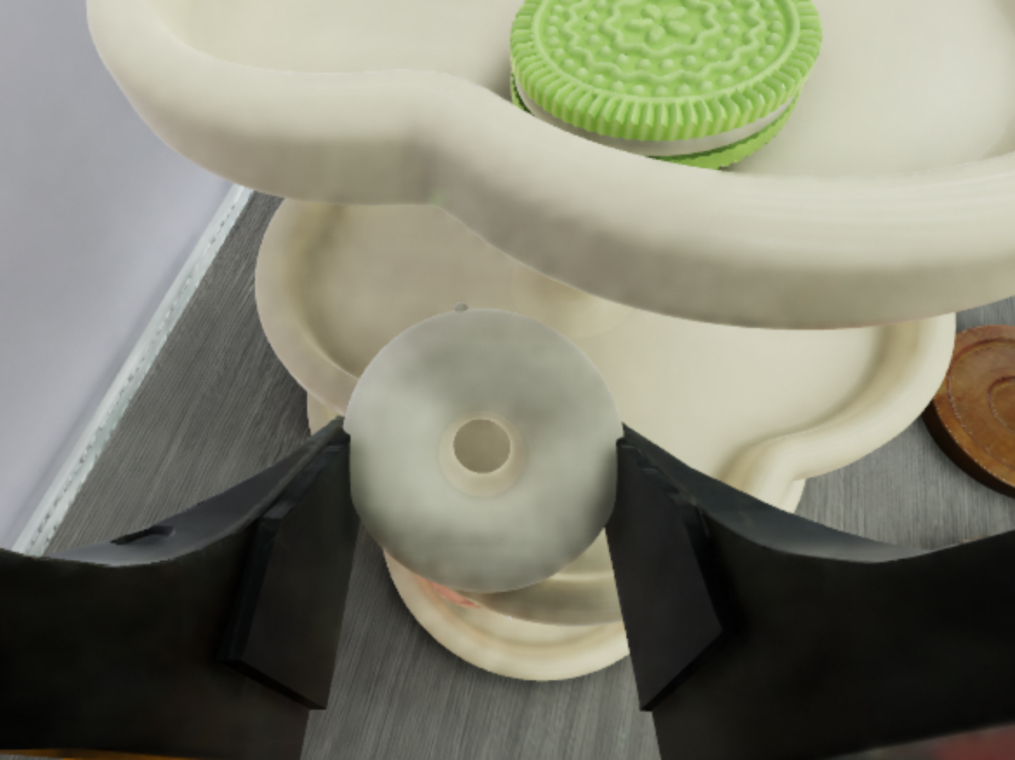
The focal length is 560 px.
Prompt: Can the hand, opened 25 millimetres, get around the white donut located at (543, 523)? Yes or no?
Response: no

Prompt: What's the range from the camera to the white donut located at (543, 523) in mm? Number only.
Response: 124

